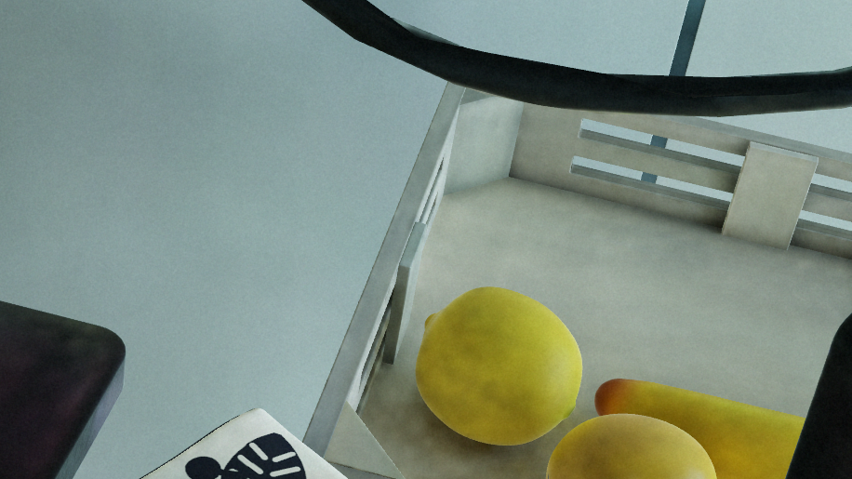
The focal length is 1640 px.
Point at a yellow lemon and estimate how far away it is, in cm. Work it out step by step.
Pixel: (521, 354)
Edges: (419, 349), (580, 384)
Span in the image = √((580 - 419)² + (384 - 349)²) = 165 px
True span ≈ 6.1 cm
Depth = focal length × true span / span in the image = 1640 × 6.1 / 165 = 60.6 cm
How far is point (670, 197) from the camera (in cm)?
75.6
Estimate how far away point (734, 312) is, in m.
0.709
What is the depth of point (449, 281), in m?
0.699
